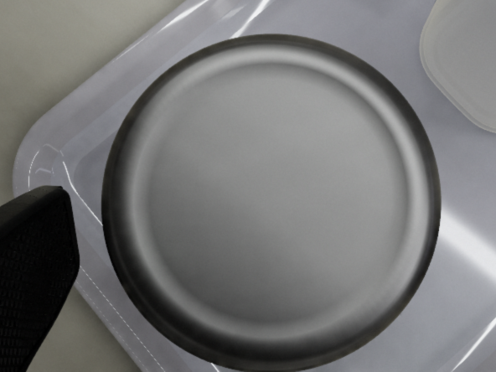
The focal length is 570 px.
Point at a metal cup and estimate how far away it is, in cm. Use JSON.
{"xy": [336, 198], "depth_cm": 10.0}
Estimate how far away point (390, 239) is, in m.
0.10
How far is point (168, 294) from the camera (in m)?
0.10
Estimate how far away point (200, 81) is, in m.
0.10
